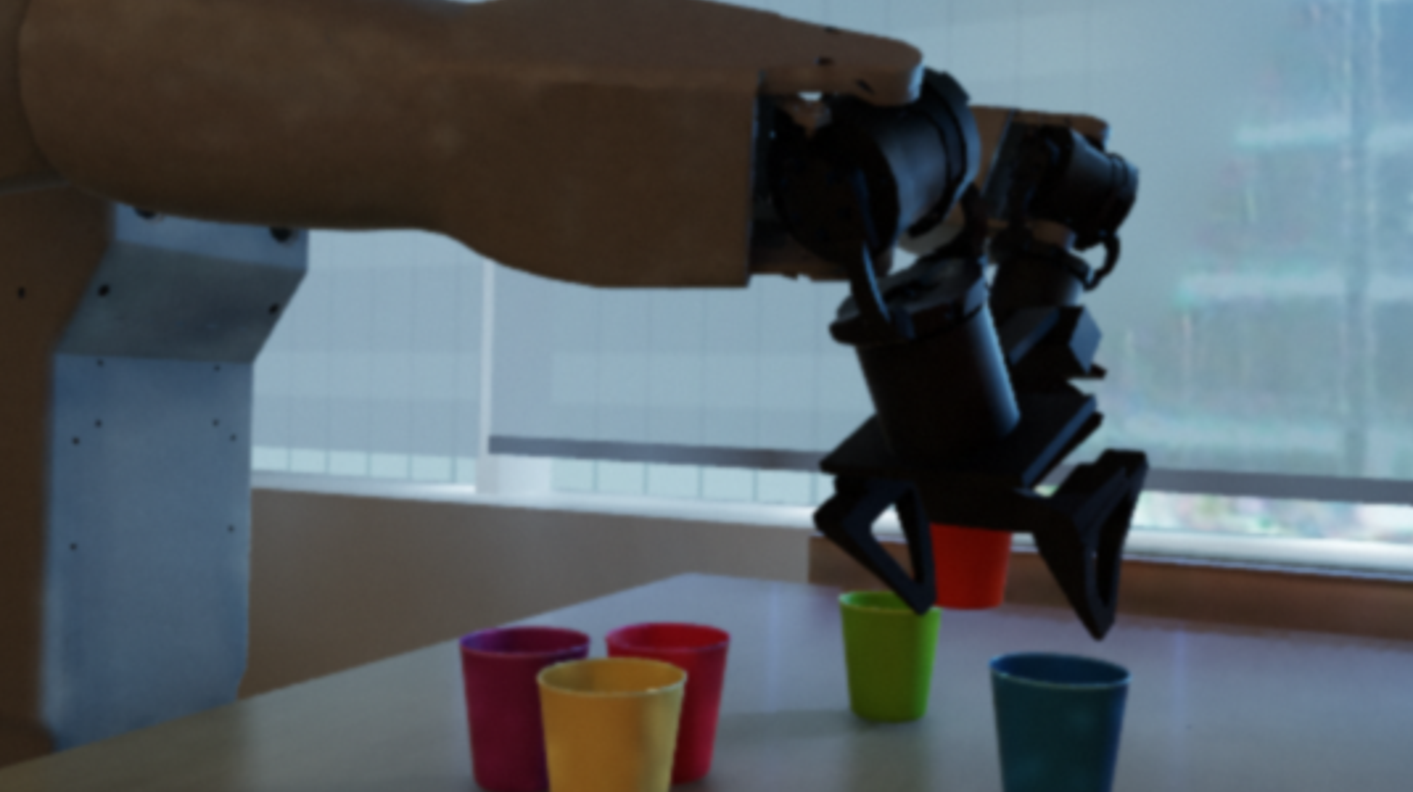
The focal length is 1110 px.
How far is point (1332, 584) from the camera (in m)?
1.15
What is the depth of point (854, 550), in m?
0.51
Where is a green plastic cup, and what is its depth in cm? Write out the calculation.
Position in the image: (880, 640)
Endpoints: (845, 657), (934, 657)
Apparent size = 934 − 845 = 89 px
Real size ≈ 6.3 cm
Depth = focal length × real size / apparent size = 1110 × 6.3 / 89 = 78.6 cm
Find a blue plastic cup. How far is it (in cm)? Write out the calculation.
Position in the image: (1065, 698)
Endpoints: (998, 743), (1119, 743)
Apparent size = 1119 − 998 = 121 px
Real size ≈ 6.2 cm
Depth = focal length × real size / apparent size = 1110 × 6.2 / 121 = 56.9 cm
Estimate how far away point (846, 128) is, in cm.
39.9
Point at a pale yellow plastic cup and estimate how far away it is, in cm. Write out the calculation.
Position in the image: (627, 740)
Endpoints: (547, 755), (673, 755)
Apparent size = 673 − 547 = 126 px
Real size ≈ 6.2 cm
Depth = focal length × real size / apparent size = 1110 × 6.2 / 126 = 54.6 cm
